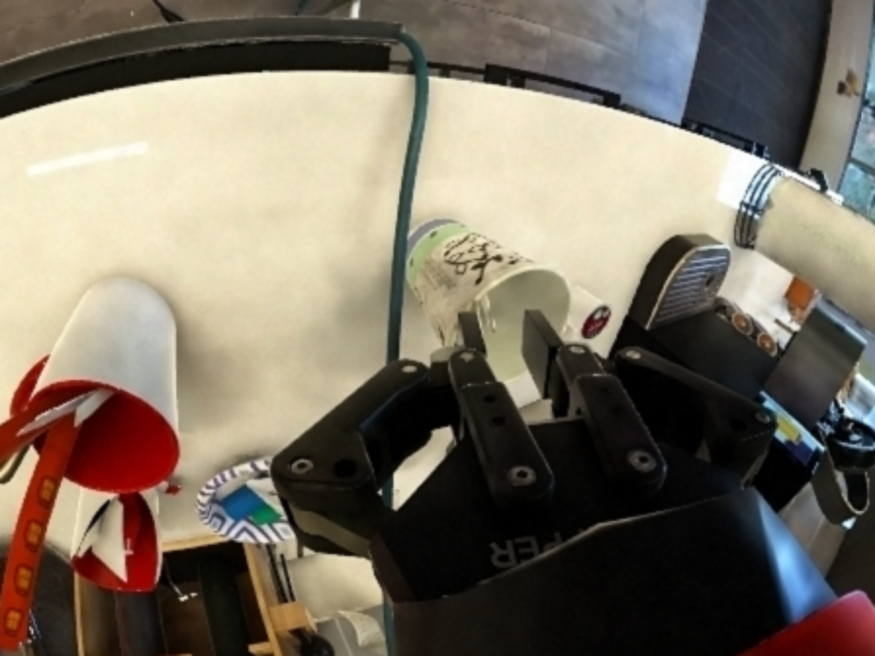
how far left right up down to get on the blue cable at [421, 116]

3.1 cm left, 9.6 cm up

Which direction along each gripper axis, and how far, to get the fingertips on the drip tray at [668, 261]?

27.1 cm right, 4.1 cm down, 27.2 cm forward

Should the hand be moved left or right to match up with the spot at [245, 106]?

left

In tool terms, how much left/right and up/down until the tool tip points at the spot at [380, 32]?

6.2 cm left, 17.1 cm up

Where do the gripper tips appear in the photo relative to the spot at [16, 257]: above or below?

below

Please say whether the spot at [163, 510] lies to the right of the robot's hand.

no

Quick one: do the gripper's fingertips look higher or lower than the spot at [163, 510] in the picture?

higher

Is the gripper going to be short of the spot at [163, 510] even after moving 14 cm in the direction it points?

no

